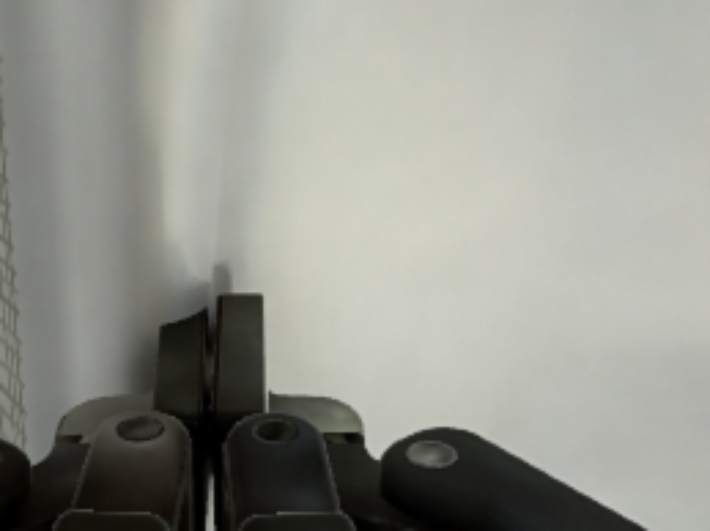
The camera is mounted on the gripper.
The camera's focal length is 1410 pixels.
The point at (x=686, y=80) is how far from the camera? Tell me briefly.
Around 9.7 inches.
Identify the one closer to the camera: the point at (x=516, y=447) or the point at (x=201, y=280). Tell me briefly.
The point at (x=201, y=280) is closest.
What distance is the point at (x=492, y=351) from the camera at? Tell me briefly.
Roughly 9.9 inches.
